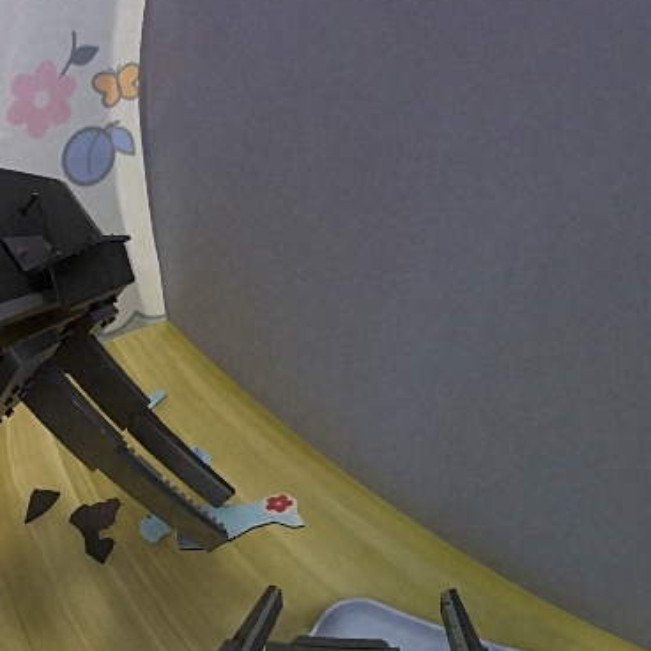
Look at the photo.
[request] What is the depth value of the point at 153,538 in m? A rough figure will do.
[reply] 0.28
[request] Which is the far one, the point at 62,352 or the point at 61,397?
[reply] point at 62,352
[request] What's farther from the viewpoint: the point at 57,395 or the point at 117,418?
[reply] point at 117,418
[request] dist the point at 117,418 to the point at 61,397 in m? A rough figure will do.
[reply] 0.04
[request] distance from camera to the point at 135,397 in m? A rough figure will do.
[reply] 0.15
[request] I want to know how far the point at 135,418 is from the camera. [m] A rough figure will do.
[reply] 0.15
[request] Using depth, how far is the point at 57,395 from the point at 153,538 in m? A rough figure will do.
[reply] 0.23
